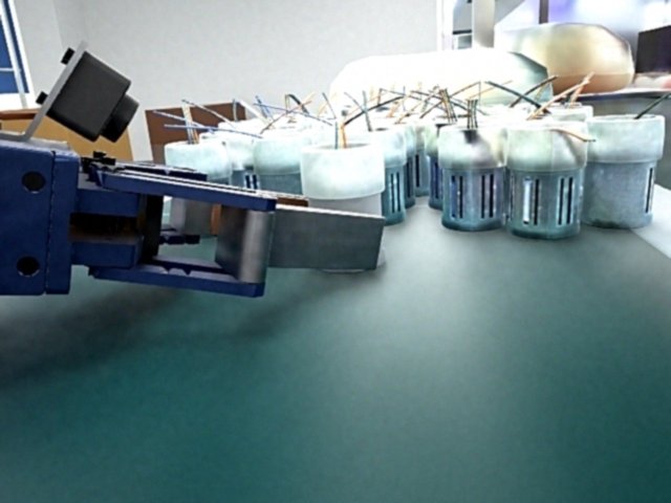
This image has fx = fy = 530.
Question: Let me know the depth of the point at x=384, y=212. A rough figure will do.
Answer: 12 in

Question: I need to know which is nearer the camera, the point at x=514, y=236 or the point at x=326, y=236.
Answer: the point at x=326, y=236

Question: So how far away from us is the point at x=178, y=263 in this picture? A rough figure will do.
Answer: 7 in

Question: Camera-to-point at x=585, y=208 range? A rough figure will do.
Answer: 11 in

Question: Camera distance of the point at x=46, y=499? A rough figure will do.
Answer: 4 in

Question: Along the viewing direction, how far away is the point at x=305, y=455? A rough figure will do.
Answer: 5 in

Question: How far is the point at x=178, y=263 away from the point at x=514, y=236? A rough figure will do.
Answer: 7 in

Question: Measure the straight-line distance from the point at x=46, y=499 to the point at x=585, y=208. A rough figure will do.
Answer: 10 in

